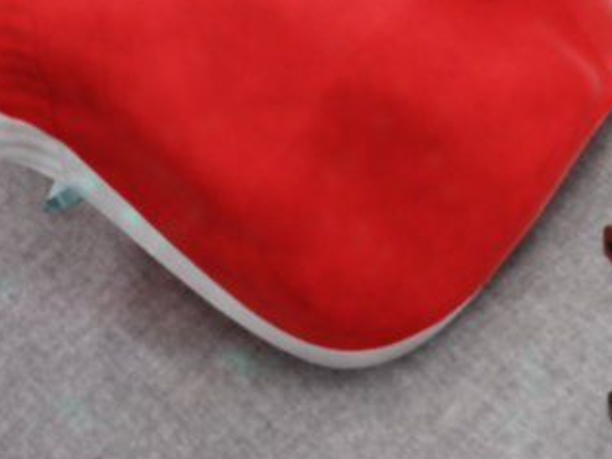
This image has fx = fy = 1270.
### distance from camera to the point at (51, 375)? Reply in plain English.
Estimated at 40.8 centimeters.

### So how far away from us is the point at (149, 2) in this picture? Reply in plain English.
About 35.2 centimeters from the camera.

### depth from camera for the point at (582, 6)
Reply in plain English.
Its depth is about 39.2 centimeters.

